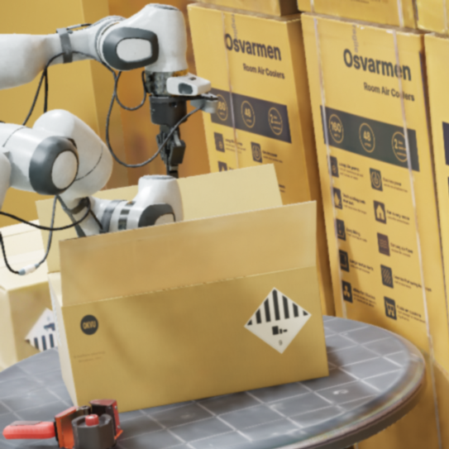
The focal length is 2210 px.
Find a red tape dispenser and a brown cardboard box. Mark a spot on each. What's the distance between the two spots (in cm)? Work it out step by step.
Red tape dispenser: pixel (77, 432), depth ~ 400.3 cm
Brown cardboard box: pixel (226, 313), depth ~ 424.0 cm
Offset in the image plane ~ 33.3 cm
Depth offset = 424.0 - 400.3 = 23.7 cm
Straight-line distance = sqrt(offset in the image plane**2 + depth offset**2) = sqrt(33.3**2 + 23.7**2) = 40.9 cm
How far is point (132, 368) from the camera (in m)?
4.22
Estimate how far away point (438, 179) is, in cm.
426.8
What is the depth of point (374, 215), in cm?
456.8
